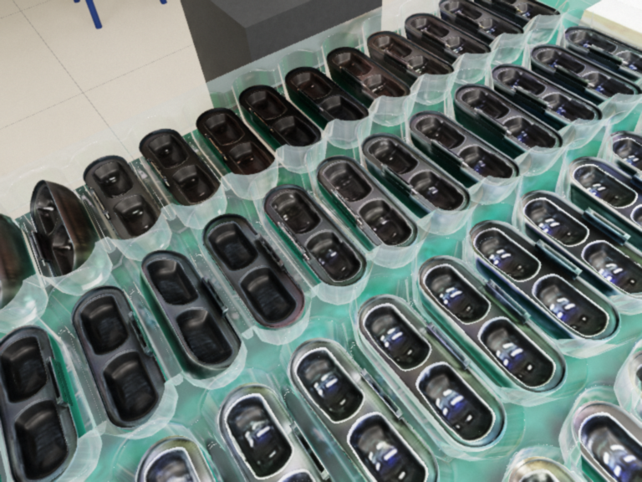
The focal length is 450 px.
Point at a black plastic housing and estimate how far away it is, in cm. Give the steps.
Pixel: (117, 351)
Edge pixels: (88, 368), (151, 345)
Apparent span = √((151 - 88)² + (368 - 345)²) = 67 px
Actual span ≈ 2.5 cm
Depth = focal length × actual span / apparent span = 450 × 2.5 / 67 = 16.8 cm
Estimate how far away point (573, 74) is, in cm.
24.7
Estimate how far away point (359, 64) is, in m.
0.282
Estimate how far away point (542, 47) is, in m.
0.272
